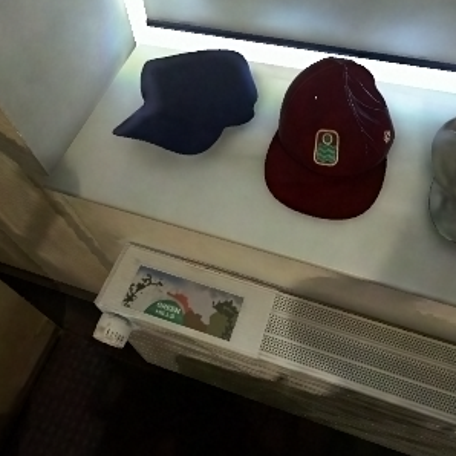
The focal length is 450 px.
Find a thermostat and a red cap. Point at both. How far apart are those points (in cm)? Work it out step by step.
Thermostat: pixel (104, 331), depth ≈ 76.3 cm
Red cap: pixel (326, 178), depth ≈ 70.1 cm
Offset across the image ≈ 44.9 cm
Depth offset = 76.3 − 70.1 = 6.2 cm
Total distance = √(offset across the image² + depth offset²) = √(44.9² + 6.2²) = 45.3 cm
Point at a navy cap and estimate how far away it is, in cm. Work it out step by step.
Pixel: (213, 83)
Edges: (140, 83), (253, 116)
Size in pixels = √((253 − 140)² + (116 − 83)²) = 118 px
Real size ≈ 19.7 cm
Depth = focal length × real size ÷ size in pixels = 450 × 19.7 ÷ 118 = 75.1 cm
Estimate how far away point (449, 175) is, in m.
0.664
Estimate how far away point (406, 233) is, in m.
0.653
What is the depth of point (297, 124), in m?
0.677
